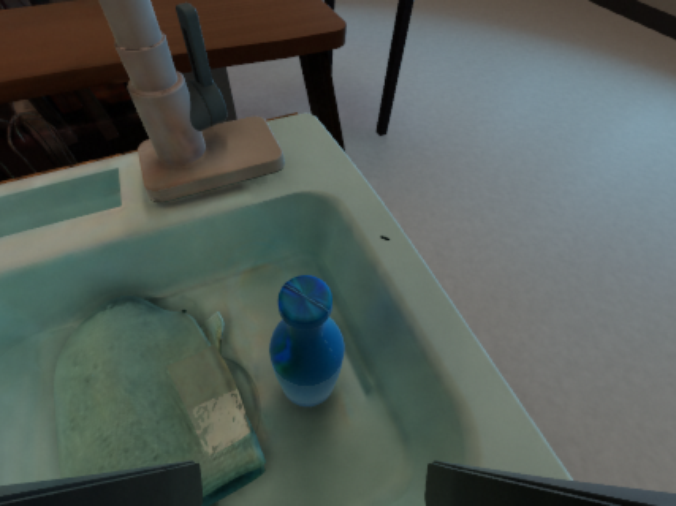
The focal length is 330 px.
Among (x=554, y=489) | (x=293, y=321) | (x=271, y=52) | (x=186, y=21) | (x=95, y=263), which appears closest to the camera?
(x=554, y=489)

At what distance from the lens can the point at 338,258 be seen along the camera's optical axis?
0.207m

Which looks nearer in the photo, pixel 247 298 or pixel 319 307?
pixel 319 307

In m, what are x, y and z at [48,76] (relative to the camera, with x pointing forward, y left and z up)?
(0.231, 0.211, 0.128)

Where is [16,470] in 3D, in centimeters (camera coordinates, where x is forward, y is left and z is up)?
(15.3, 15.6, -10.6)

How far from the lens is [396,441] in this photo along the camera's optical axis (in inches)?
6.88

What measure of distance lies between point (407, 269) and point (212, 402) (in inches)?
4.81

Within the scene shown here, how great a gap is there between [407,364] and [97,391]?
15.6cm

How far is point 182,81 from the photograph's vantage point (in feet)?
0.532

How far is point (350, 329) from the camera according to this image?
208 millimetres

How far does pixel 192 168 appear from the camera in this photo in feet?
0.612

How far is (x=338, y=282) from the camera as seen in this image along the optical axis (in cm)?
21.7

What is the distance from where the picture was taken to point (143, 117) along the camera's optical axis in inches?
6.47

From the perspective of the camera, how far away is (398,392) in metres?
0.176

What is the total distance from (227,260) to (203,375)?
71 millimetres

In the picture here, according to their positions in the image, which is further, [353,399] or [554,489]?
[353,399]

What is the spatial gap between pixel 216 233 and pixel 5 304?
113 millimetres
